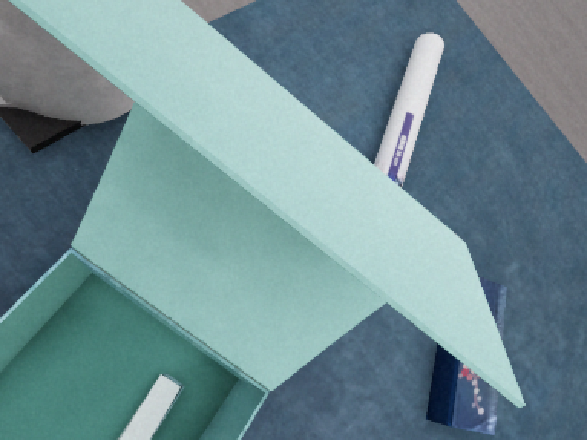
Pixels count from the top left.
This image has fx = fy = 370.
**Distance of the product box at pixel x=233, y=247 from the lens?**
Approx. 0.207 metres.

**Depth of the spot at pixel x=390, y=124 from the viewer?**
Approx. 0.439 metres.

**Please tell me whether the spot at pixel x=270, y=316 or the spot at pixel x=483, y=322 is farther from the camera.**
The spot at pixel x=270, y=316.

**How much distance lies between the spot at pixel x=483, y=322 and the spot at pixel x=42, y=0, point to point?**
Approx. 0.144 metres.

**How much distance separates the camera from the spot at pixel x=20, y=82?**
Approx. 0.301 metres.

